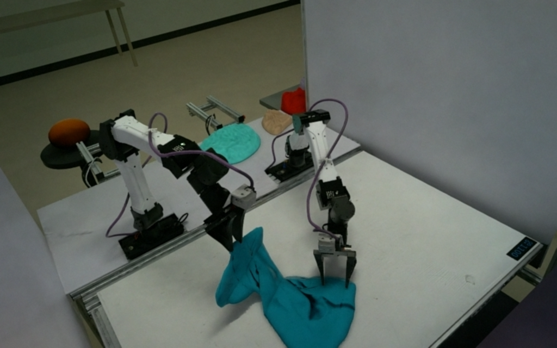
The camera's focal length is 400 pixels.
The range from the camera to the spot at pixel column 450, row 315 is 1010 mm.
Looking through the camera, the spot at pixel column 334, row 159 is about 1658 mm away.
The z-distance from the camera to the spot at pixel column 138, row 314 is 1093 mm.
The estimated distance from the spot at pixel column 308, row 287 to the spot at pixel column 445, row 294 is 367 mm.
